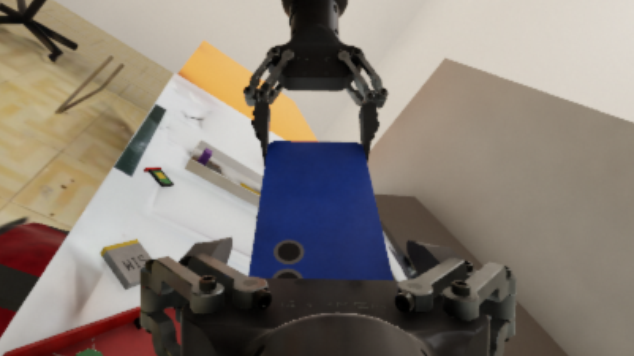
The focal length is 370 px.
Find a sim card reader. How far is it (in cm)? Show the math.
Location: (125, 260)
Edge pixels: (112, 272), (145, 248)
Span in the image = √((145 − 112)² + (272 − 248)²) = 41 px
Real span ≈ 3.9 cm
Distance = focal length × real span ÷ span in the image = 370 × 3.9 ÷ 41 = 35.2 cm
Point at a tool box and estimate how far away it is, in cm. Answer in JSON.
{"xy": [231, 178], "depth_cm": 63.8}
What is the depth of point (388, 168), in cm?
102.1
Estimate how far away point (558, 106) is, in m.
0.69
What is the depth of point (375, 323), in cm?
8.5
